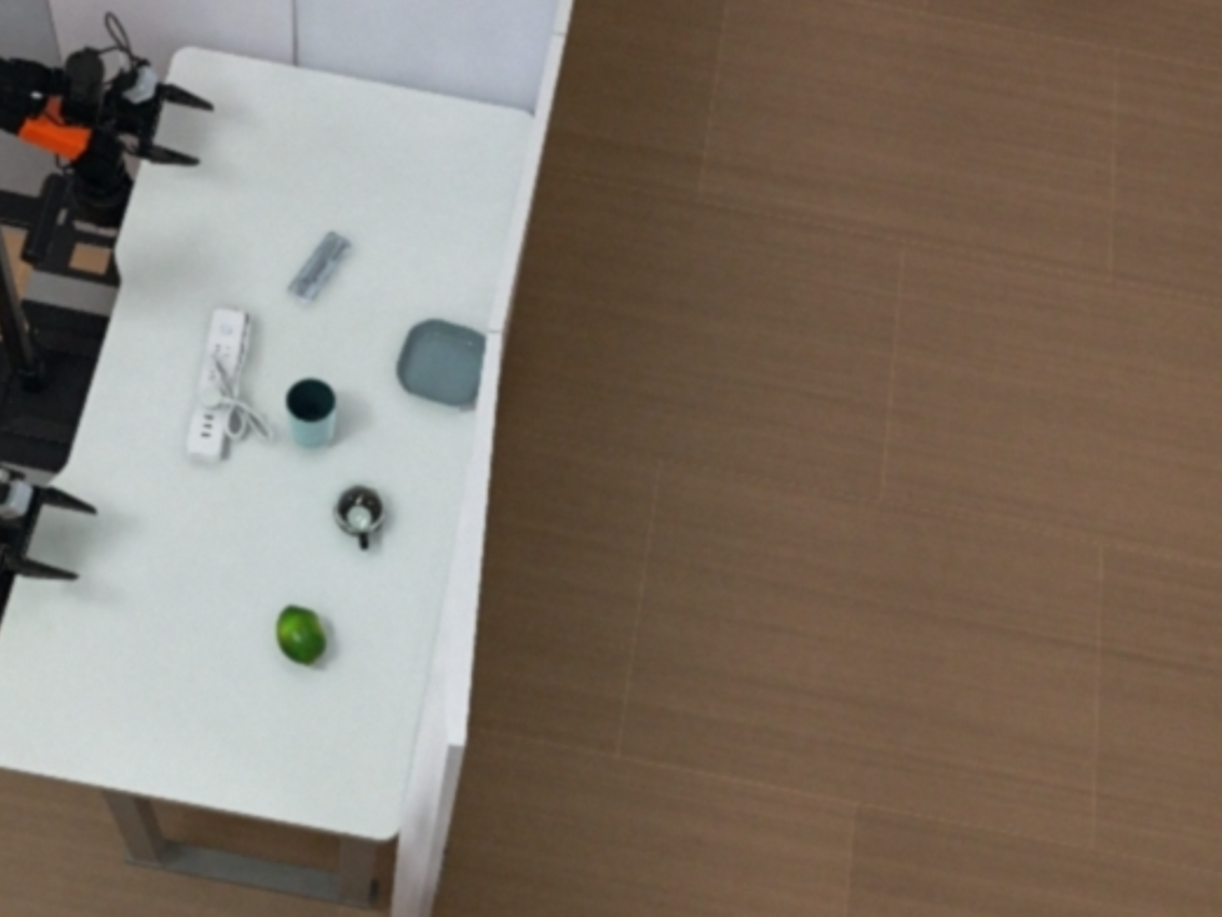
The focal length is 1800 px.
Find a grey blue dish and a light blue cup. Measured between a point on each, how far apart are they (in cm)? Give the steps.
Grey blue dish: pixel (432, 355), depth ≈ 271.1 cm
Light blue cup: pixel (317, 406), depth ≈ 263.6 cm
Gap in the image plane ≈ 18.5 cm
Depth gap = 271.1 - 263.6 = 7.5 cm
Distance = sqrt(gap in the image plane^2 + depth gap^2) = sqrt(18.5^2 + 7.5^2) = 20.0 cm
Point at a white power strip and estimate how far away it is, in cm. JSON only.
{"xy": [219, 348], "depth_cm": 265.8}
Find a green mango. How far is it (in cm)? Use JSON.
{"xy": [303, 643], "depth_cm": 244.6}
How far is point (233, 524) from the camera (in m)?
2.577
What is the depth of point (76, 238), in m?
2.858
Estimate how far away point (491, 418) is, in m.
1.879
